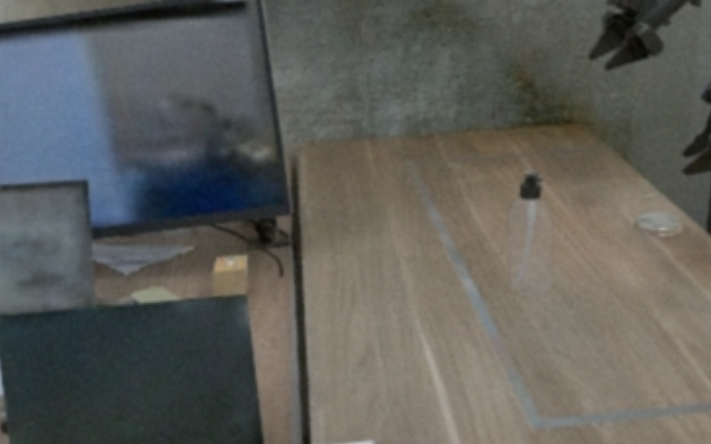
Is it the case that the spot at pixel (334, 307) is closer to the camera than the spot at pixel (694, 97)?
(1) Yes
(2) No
(1)
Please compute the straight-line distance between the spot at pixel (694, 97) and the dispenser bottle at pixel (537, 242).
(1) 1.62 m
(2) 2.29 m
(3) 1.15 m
(3)
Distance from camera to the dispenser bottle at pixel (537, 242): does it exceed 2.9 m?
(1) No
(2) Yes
(1)
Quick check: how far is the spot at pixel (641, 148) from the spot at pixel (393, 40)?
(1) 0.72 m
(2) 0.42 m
(1)
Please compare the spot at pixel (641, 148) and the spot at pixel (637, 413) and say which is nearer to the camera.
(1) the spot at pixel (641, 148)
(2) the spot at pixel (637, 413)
(2)
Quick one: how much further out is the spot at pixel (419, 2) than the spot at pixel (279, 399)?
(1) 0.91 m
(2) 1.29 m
(1)
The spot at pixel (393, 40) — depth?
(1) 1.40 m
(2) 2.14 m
(2)
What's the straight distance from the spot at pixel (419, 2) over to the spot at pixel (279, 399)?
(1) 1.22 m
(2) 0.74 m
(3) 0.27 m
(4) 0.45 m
(1)
